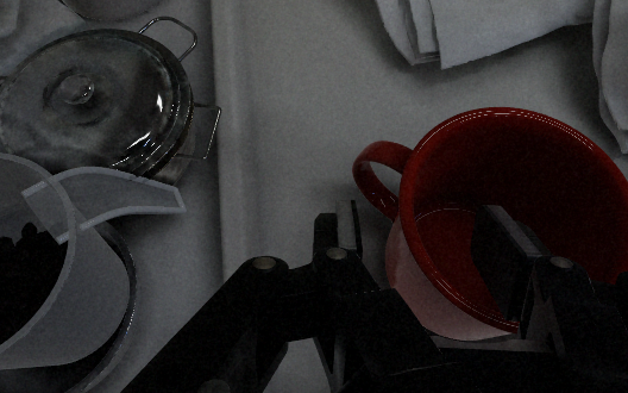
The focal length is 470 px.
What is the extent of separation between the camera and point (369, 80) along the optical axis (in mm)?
295

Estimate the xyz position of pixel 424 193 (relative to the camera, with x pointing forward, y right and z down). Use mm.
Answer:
(239, 56, -2)

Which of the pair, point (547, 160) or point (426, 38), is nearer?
point (547, 160)

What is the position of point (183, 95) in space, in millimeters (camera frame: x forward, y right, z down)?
(243, -68, -53)

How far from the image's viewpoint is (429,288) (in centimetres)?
18.2

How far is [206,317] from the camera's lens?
99mm

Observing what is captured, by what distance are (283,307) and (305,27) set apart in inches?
9.49

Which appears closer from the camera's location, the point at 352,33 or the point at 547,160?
the point at 547,160

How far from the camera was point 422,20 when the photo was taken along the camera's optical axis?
28.2 cm

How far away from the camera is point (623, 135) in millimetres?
269

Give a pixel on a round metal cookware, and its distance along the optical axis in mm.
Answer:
[179,70], 249 mm

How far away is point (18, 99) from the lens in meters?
0.231

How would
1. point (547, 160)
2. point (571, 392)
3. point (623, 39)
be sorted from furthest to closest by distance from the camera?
point (623, 39) → point (547, 160) → point (571, 392)

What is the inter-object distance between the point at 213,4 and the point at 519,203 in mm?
211

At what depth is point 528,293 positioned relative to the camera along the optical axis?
0.125 meters

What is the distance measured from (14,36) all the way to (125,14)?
6.8 centimetres

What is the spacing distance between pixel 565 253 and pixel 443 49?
0.133 metres

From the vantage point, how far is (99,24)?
1.037 feet
